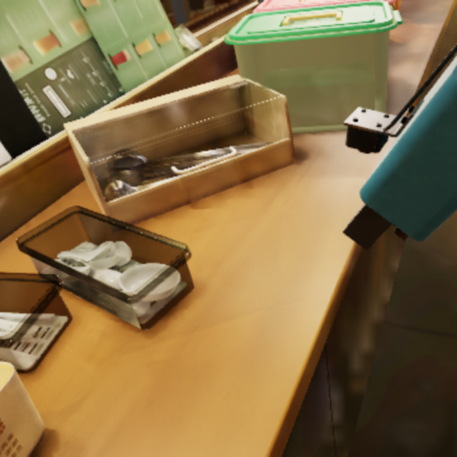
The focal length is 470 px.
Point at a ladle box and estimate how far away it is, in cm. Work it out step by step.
Location: (164, 139)
Endpoints: (85, 178), (290, 119)
Size in pixels = √((290 − 85)² + (178 − 119)²) = 213 px
Real size ≈ 37.3 cm
Depth = focal length × real size ÷ size in pixels = 470 × 37.3 ÷ 213 = 82.3 cm
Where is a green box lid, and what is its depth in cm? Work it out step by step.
Location: (325, 14)
Endpoints: (231, 29), (399, 14)
Size in pixels = √((399 − 231)² + (29 − 14)²) = 169 px
Real size ≈ 34.9 cm
Depth = focal length × real size ÷ size in pixels = 470 × 34.9 ÷ 169 = 97.1 cm
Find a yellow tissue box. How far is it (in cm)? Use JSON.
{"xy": [3, 427], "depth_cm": 42.4}
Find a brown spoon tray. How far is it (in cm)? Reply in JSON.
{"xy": [128, 312], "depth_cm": 58.6}
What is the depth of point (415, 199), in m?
0.244
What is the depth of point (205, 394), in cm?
50.4
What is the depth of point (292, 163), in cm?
91.9
